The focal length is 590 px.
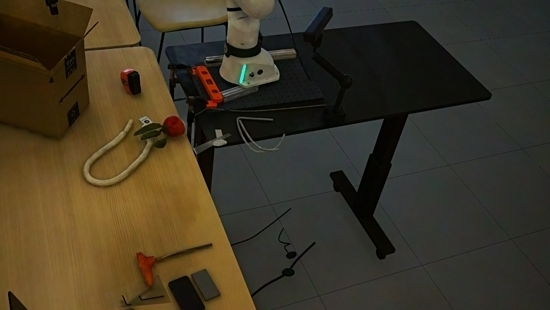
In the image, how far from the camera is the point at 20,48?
1.976 m

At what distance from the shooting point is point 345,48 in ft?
8.189

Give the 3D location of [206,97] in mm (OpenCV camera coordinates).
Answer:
(-244, -204, 2100)

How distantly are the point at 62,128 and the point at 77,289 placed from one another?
1.963ft

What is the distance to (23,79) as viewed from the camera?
1.771 metres

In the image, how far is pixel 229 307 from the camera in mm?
1535

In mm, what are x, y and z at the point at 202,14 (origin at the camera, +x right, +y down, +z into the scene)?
(-379, -737, 3093)

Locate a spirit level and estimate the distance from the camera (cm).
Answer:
[218,98], 206.3 cm

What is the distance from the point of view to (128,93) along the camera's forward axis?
211.9 cm

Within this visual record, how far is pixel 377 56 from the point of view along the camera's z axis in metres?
2.488

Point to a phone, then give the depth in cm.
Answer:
[183,290], 154.0 cm

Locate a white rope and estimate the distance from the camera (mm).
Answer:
[87,178], 1776 mm

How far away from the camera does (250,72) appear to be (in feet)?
6.961

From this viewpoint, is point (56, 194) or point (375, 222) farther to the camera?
point (375, 222)

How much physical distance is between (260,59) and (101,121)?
23.42 inches

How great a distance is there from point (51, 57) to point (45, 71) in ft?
0.855

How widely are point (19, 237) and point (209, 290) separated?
0.541 meters

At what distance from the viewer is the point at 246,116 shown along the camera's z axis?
2074mm

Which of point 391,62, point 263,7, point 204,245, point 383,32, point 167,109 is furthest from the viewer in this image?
point 383,32

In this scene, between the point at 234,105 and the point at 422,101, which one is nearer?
the point at 234,105

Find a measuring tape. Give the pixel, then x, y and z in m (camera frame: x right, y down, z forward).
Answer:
[130, 85], at (-0.510, -0.246, 2.084)
